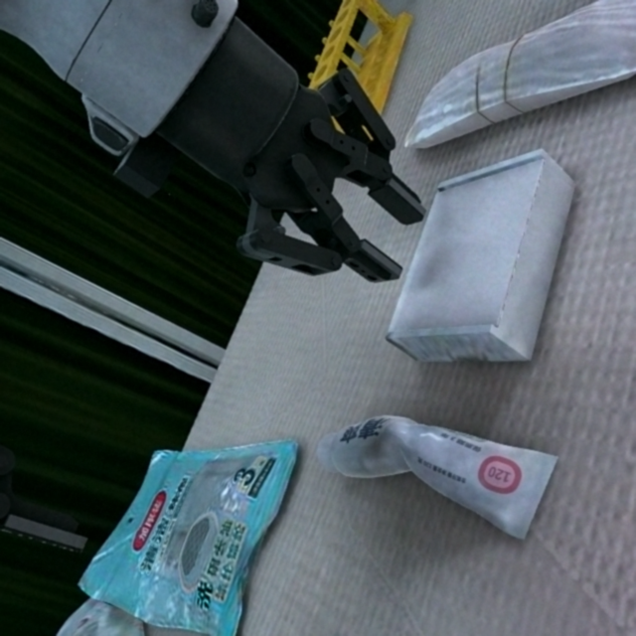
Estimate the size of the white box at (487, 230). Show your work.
Actual size: about 13.9 cm
Endpoints: (454, 360), (506, 159)
Size in the image = sqrt((506 - 454)^2 + (360 - 159)^2) = 208 px
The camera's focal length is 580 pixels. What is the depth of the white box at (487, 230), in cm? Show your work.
Distance = focal length * actual size / size in the image = 580 * 13.9 / 208 = 38.8 cm
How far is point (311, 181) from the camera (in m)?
0.34
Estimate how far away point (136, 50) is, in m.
0.27
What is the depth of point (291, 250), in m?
0.33
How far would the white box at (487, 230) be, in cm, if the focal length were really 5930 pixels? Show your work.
Distance = focal length * actual size / size in the image = 5930 * 13.9 / 208 = 396.3 cm
